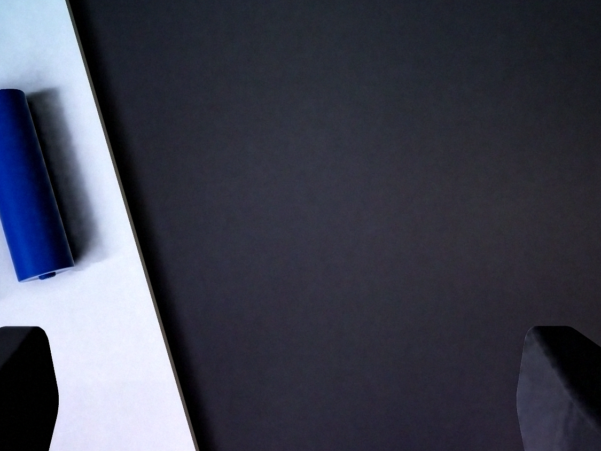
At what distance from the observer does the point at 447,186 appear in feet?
0.758

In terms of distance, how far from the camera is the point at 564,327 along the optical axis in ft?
0.249

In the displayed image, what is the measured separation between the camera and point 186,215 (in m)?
0.229

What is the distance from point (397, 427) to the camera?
22.6 cm

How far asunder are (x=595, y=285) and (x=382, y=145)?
74mm

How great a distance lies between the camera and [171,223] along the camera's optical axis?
0.750 feet

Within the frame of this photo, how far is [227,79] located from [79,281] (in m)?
0.071

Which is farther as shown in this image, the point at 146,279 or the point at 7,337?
the point at 146,279

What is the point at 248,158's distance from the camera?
9.07 inches

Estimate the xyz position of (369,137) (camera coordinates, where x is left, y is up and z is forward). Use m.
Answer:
(-0.020, 0.025, 0.231)

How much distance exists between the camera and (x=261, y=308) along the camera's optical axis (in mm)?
228

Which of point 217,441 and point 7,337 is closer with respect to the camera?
point 7,337

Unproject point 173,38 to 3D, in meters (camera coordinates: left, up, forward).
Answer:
(0.037, 0.054, 0.232)

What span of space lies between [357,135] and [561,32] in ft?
0.223

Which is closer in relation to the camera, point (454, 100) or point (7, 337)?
point (7, 337)

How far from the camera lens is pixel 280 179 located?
0.230 meters

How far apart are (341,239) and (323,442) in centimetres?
5.8
